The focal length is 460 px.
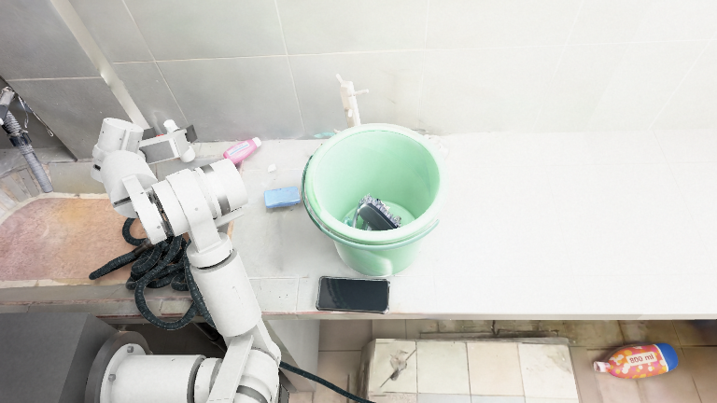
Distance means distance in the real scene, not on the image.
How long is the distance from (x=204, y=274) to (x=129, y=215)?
5.93 inches

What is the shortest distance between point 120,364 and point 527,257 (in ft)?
3.068

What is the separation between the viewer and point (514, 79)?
122.8 centimetres

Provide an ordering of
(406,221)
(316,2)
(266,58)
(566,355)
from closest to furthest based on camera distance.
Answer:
(316,2)
(266,58)
(406,221)
(566,355)

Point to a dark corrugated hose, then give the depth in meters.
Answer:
(105, 269), 1.251 meters

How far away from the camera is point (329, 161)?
1.078 metres

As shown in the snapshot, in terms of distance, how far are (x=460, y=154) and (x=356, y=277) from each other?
0.499m

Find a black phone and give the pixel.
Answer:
(343, 294)

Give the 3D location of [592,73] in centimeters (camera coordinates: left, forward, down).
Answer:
(-61.3, 120.7, -33.6)

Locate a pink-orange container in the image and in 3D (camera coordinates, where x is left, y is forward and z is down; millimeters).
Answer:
(642, 367), at (-1155, 1872, 673)

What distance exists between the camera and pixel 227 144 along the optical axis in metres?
1.452

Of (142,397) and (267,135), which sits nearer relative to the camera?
(142,397)

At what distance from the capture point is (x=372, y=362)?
190.0 centimetres

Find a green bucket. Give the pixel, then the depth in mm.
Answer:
(406, 182), 1188 mm

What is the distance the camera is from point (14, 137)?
126.1 centimetres

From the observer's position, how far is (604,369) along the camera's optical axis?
186.7cm

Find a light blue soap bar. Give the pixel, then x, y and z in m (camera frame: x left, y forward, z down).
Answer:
(282, 196), at (0.212, 1.284, -0.014)

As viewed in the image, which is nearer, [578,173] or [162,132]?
[578,173]

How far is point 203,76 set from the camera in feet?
4.027

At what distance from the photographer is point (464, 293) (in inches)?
44.94

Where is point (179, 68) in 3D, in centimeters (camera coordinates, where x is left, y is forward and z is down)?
(46.8, 120.7, -34.9)

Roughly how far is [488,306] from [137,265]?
36.01 inches

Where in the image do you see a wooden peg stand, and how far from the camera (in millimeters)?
(349,90), 1107 millimeters
